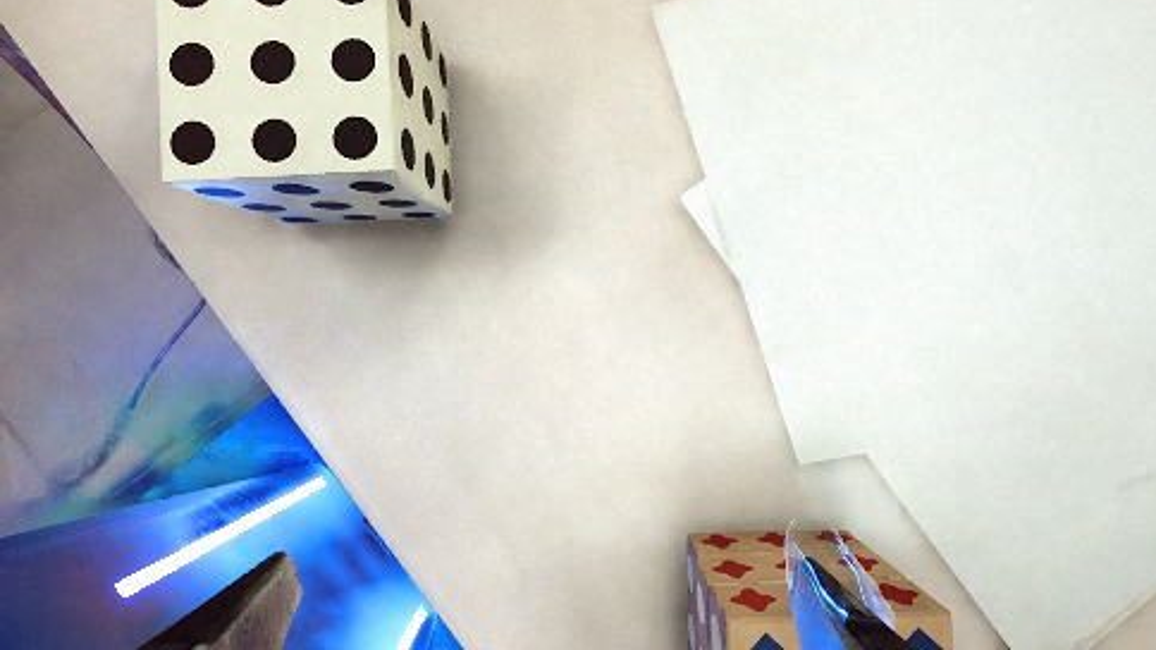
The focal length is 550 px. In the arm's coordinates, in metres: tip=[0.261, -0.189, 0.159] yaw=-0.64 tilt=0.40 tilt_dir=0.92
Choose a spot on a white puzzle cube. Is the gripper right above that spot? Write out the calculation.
White puzzle cube: pixel (251, 82)
Spot straight below the gripper: (572, 452)
Offset right in the image ≈ -0.077 m
Offset up in the image ≈ 0.105 m
Image right, in the arm's axes = (cos(yaw), sin(yaw)) = (cos(-0.64), sin(-0.64)) = (0.802, -0.597)
Image up, in the arm's axes = (-sin(yaw), cos(yaw)) = (0.597, 0.802)
Move = offset right × image right + offset up × image up = -0.077 × (0.802, -0.597) + 0.105 × (0.597, 0.802) = (0.001, 0.130) m
Goal = tip + move = (0.261, -0.189) + (0.001, 0.130) = (0.262, -0.059) m
Length of the move = √(0.001² + 0.130²) = 0.130 m
Lined up (within 0.02 m)? 0.130 ≥ 0.02, so no
